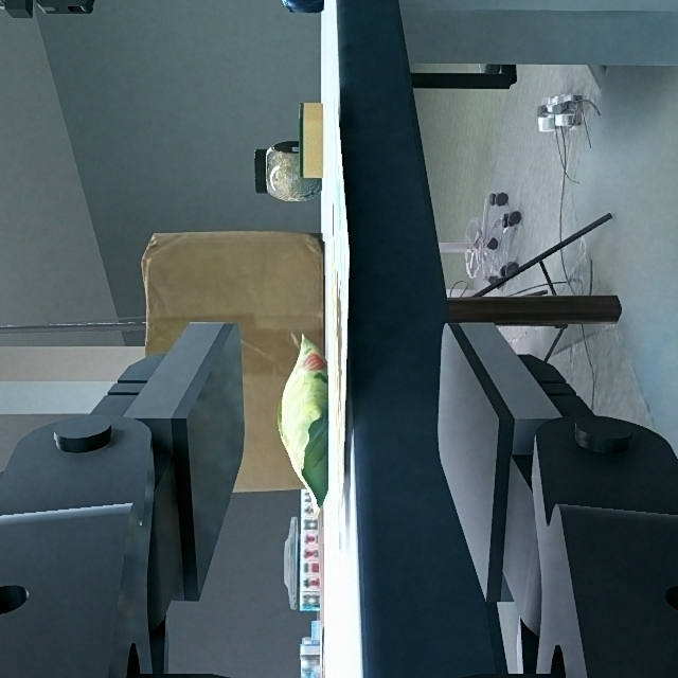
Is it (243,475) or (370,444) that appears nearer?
(370,444)

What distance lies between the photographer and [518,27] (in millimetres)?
1060

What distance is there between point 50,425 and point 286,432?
18.45 inches

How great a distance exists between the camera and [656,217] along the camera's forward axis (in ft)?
5.60

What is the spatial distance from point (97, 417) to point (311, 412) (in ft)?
1.45

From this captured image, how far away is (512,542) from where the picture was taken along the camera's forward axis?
79mm

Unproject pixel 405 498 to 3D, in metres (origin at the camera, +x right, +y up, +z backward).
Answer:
(0.014, -0.034, -0.161)

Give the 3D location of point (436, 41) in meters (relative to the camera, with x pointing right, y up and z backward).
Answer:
(0.138, 0.417, -1.073)

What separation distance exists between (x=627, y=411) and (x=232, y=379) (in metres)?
1.91

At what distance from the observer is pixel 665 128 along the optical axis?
5.445ft

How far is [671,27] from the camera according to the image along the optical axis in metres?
1.06

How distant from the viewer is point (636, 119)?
181.4 cm

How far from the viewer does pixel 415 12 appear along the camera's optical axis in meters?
1.04

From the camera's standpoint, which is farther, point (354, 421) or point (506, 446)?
point (354, 421)

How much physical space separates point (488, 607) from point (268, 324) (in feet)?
1.77

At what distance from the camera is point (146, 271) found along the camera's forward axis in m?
0.67

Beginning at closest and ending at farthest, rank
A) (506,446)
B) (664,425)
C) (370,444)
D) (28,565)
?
(28,565) < (506,446) < (370,444) < (664,425)

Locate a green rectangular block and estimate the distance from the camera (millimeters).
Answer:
(313, 163), 908 millimeters
